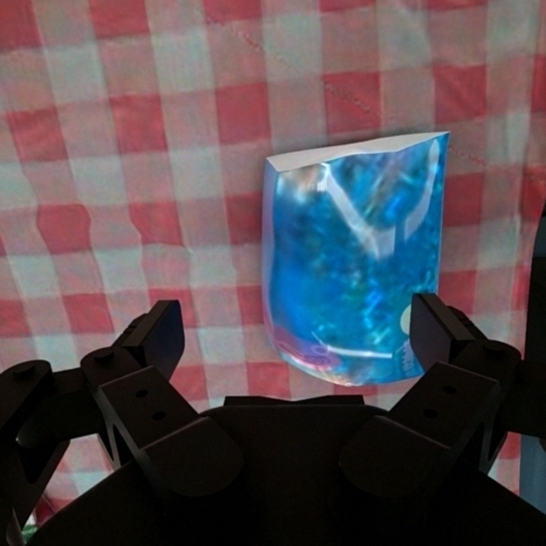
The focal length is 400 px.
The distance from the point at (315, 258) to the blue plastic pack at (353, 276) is 2 centimetres.
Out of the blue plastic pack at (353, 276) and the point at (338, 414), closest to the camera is the point at (338, 414).
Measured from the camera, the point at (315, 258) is 20 centimetres away.
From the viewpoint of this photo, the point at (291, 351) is 24 centimetres away.
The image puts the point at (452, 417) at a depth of 7 centimetres.
